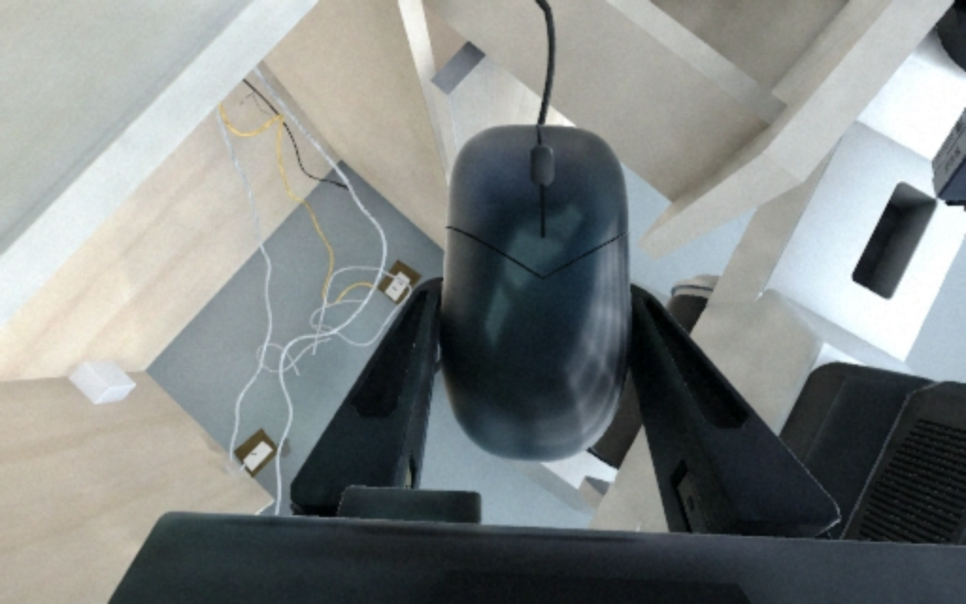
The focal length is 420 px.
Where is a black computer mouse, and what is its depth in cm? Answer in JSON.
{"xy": [512, 344], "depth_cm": 9.9}
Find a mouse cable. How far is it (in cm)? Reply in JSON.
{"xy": [551, 36], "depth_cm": 12.6}
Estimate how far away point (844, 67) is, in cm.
15.3
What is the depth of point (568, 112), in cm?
27.4
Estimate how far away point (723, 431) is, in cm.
7.7
